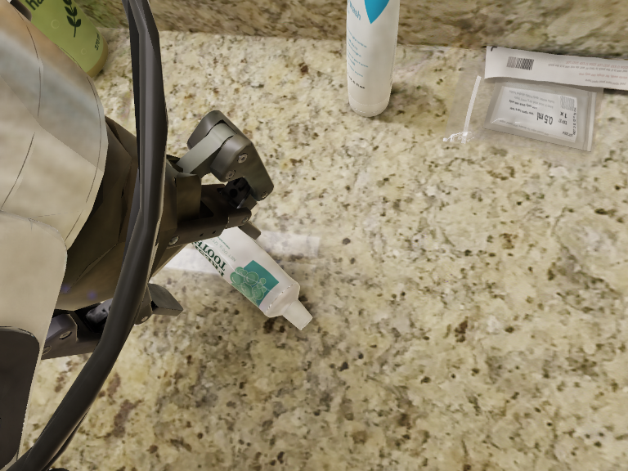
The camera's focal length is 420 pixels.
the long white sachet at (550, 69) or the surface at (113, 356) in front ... the surface at (113, 356)
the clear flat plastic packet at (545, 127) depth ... 0.351 meters
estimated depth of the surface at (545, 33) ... 0.353 meters
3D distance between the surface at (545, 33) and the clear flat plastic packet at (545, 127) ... 0.080 meters
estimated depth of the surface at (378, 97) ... 0.346 meters
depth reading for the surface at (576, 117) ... 0.351 meters
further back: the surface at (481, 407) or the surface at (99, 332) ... the surface at (481, 407)
